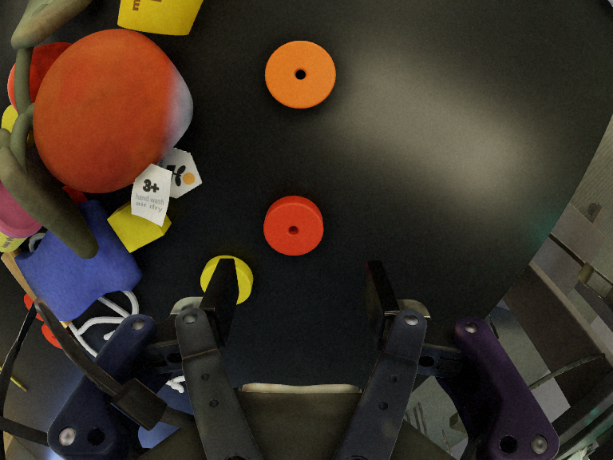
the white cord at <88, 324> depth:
22.0 centimeters
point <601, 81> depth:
13.3 centimeters
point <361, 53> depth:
14.0 centimeters
